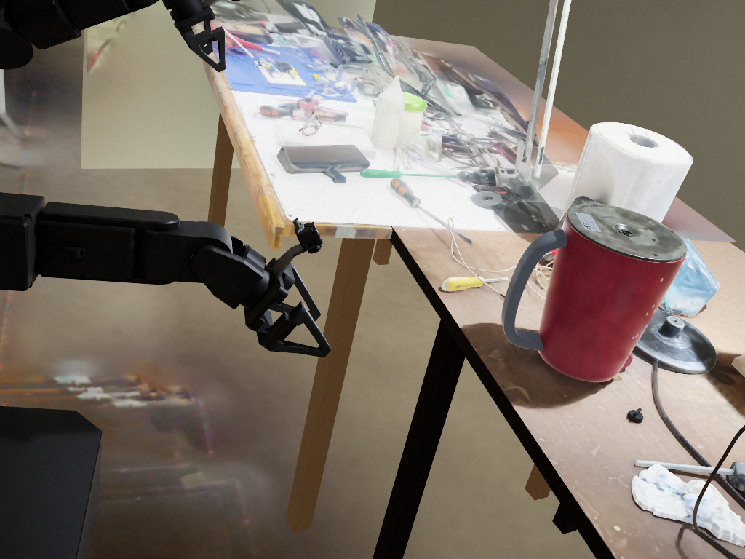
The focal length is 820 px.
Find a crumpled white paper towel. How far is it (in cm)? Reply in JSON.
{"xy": [650, 481], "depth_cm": 93.8}
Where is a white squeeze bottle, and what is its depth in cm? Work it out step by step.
Position in the image: (391, 121)
Opposite edges: (382, 149), (396, 75)
Apparent size = √((396 - 382)² + (149 - 75)²) = 75 px
Actual size ≈ 15.4 cm
Depth = focal length × actual size / apparent size = 820 × 15.4 / 75 = 168.4 cm
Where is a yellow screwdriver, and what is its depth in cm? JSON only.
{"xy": [448, 284], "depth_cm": 124.3}
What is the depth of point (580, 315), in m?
1.048
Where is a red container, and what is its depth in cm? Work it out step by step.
Position in the image: (594, 297)
Opposite edges: (520, 259), (647, 325)
Apparent size = √((647 - 520)² + (325 - 259)²) = 143 px
Actual size ≈ 18.4 cm
Depth = focal length × actual size / apparent size = 820 × 18.4 / 143 = 105.5 cm
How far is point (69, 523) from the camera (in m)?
1.481
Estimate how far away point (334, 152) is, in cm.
159.6
